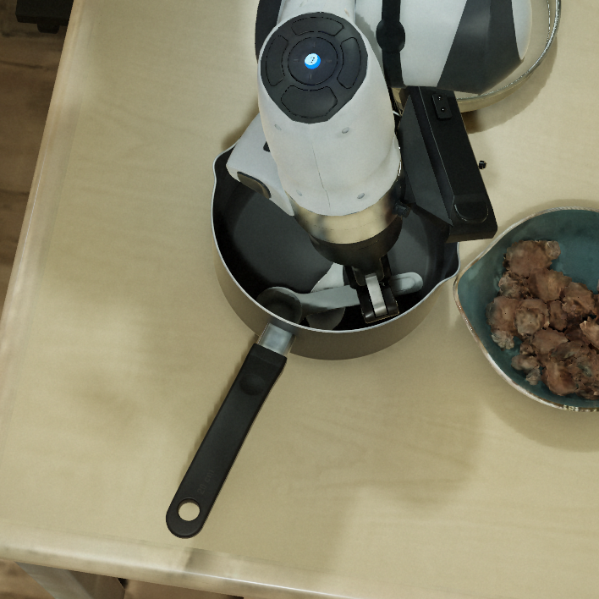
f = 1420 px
Between the spot at pixel column 69, row 510 and the spot at pixel column 233, row 46, how far is it (cm)? Reply in plain English.
Approximately 44 cm.
Distance of the spot at pixel column 309, row 381 from the lens (cm)? Reply in plain English.
Close to 120 cm.
Find the real distance, not the image one, between the spot at pixel column 584, row 475 and the spot at pixel column 242, row 518. Measure in cm. Reply in plain English.
My estimate is 29 cm.
